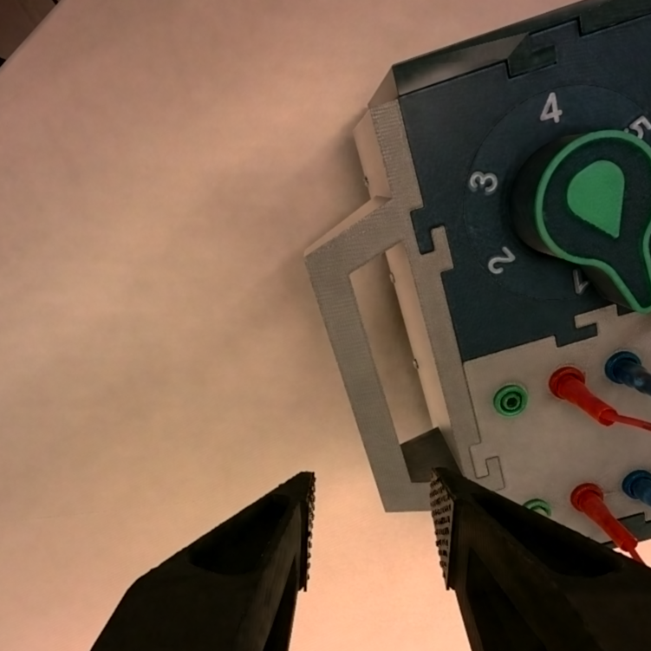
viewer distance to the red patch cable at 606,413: 16.4cm
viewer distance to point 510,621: 10.1cm
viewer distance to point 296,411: 28.4cm
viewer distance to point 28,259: 25.5cm
